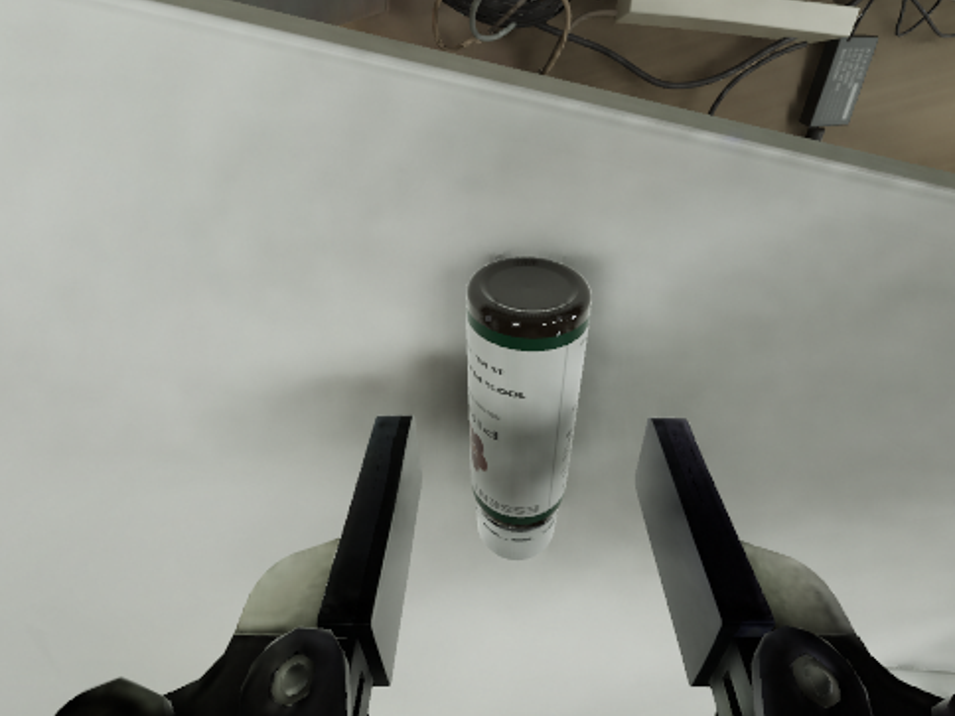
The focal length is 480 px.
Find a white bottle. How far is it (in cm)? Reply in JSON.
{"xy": [529, 348], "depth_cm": 8.4}
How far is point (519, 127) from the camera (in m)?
0.087
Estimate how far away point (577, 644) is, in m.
0.202
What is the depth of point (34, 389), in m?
0.122
